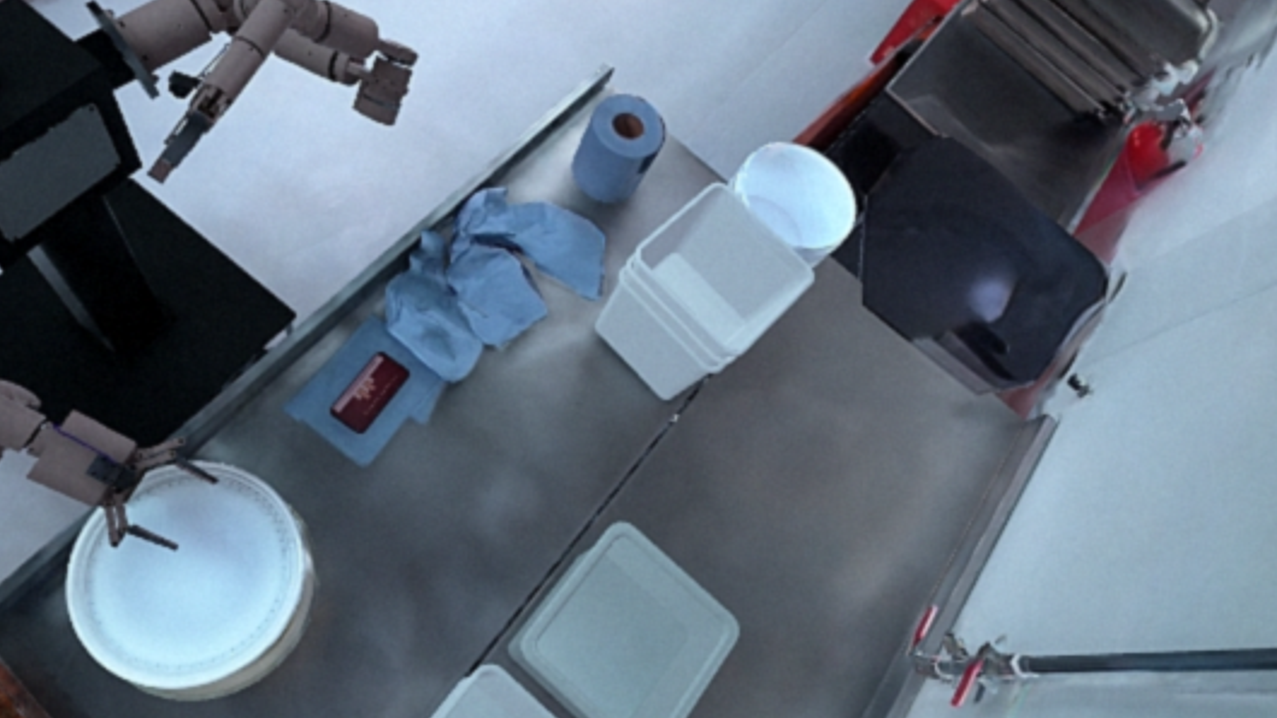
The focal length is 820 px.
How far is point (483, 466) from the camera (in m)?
1.45
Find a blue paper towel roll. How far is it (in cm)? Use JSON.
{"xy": [615, 145], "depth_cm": 156.4}
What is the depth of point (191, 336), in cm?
199.5
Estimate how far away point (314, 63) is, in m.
1.41
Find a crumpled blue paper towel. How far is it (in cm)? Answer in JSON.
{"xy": [509, 312], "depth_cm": 156.0}
